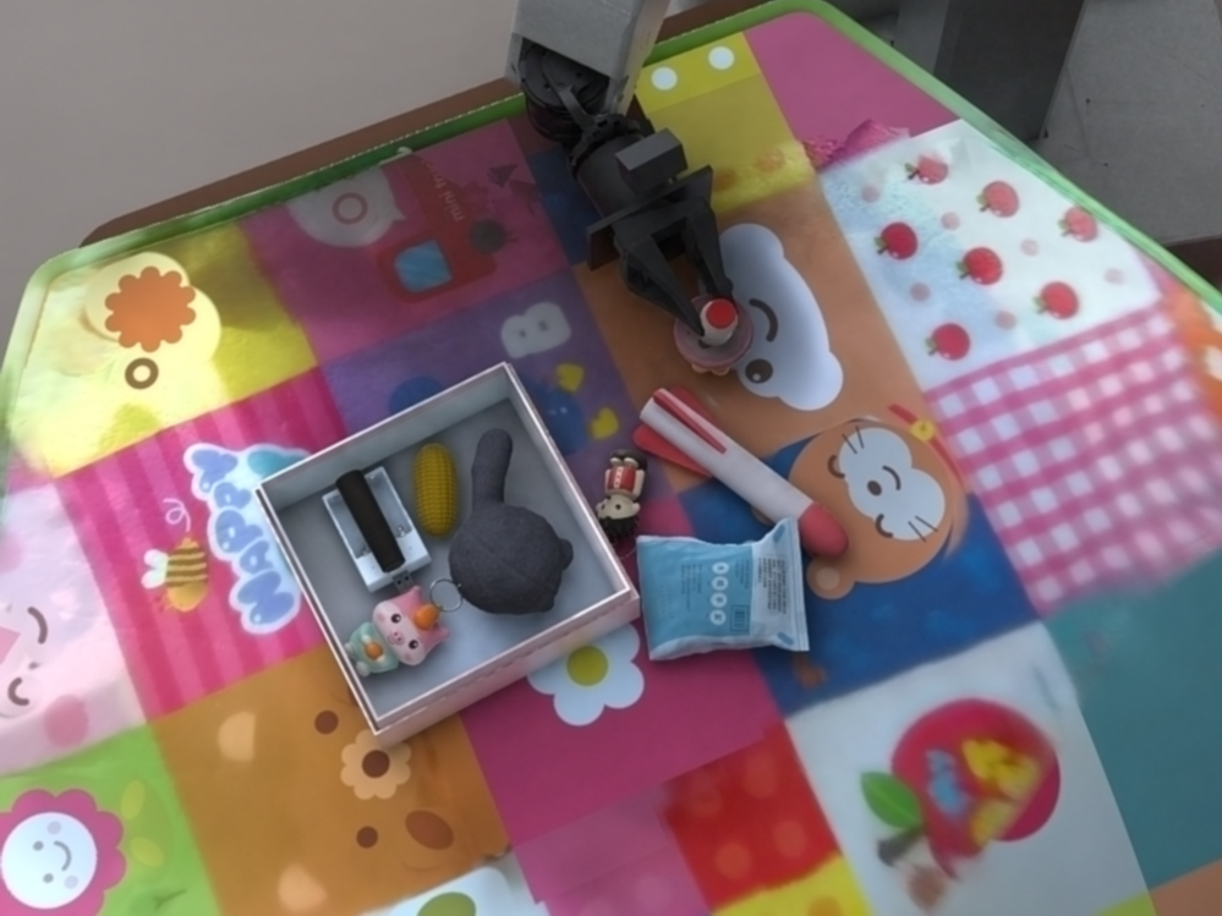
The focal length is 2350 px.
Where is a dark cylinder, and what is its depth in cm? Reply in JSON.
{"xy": [395, 559], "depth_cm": 162.4}
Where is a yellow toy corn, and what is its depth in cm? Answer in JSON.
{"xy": [431, 493], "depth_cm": 165.3}
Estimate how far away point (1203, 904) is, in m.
1.688
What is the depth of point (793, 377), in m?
1.740
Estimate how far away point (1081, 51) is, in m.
2.173
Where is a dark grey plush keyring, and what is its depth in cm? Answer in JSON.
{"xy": [527, 574], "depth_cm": 159.8}
